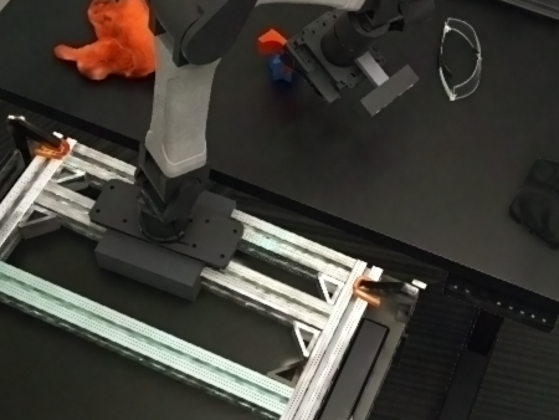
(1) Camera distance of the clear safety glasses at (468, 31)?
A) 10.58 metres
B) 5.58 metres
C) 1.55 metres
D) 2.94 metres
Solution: C)
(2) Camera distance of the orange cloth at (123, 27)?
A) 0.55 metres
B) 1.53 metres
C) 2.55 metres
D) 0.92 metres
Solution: B)
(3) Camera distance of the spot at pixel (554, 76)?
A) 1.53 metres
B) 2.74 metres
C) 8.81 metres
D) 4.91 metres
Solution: A)
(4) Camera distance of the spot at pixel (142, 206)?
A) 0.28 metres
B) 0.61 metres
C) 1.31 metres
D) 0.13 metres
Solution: C)
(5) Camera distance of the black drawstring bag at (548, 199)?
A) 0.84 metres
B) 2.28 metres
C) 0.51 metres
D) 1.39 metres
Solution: D)
